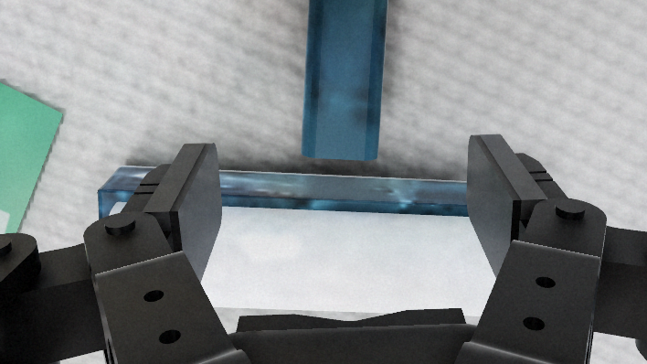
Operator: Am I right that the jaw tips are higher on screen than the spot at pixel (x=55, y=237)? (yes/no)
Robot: yes
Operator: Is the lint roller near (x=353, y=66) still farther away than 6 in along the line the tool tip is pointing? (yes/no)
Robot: no
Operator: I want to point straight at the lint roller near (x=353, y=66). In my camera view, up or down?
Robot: up
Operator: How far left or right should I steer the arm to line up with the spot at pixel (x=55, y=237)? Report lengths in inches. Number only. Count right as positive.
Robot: -4.6
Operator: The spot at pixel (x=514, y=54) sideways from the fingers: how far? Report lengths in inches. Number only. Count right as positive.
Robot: 2.6
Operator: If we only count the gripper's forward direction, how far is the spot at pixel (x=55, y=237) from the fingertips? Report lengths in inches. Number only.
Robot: 3.6
